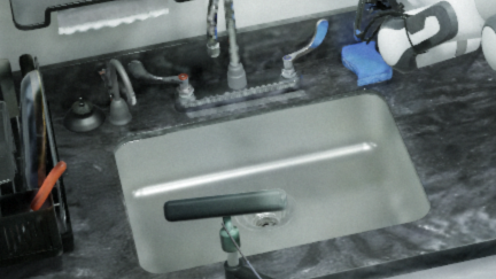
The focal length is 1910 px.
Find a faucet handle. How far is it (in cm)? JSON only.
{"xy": [318, 32], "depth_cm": 369.4}
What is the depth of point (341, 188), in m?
3.68
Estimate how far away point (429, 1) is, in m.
3.22
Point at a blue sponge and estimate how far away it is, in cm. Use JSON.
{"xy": [376, 69], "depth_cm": 369.6}
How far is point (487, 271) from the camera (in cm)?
337.9
